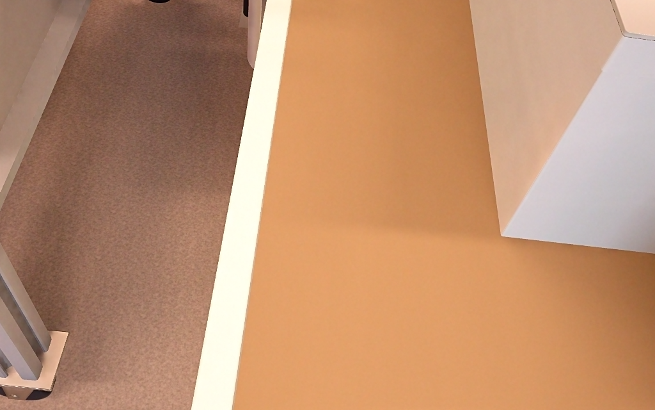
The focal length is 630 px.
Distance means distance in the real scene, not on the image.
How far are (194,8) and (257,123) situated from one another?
789 millimetres

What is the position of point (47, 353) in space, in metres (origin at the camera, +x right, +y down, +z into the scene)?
(-0.244, 0.129, 0.553)

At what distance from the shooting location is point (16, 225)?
2.364 ft

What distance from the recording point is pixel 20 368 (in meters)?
0.518

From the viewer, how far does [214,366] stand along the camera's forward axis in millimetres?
200

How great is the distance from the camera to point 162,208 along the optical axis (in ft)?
2.486

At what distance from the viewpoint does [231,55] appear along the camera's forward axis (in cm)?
93.1

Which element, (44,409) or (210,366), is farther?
(44,409)

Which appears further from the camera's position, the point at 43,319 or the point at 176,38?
the point at 176,38

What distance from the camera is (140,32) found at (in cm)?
93.6

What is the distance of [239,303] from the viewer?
21.4 centimetres

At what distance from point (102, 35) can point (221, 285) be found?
810 mm

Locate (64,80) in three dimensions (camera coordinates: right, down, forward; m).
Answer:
(-0.357, -0.169, 0.861)

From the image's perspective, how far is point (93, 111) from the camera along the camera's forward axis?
0.835 metres

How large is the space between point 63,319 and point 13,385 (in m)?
0.133

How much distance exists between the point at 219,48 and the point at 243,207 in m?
0.747

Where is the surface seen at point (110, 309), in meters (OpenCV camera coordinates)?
(-0.230, 0.111, 0.674)

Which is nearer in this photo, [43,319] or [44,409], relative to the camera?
[44,409]

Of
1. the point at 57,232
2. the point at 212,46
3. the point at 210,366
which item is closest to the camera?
the point at 210,366

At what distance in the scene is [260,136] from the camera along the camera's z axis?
0.259 meters

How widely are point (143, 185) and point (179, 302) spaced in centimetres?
16.8

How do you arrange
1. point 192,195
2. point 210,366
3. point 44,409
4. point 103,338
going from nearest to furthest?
point 210,366
point 44,409
point 103,338
point 192,195
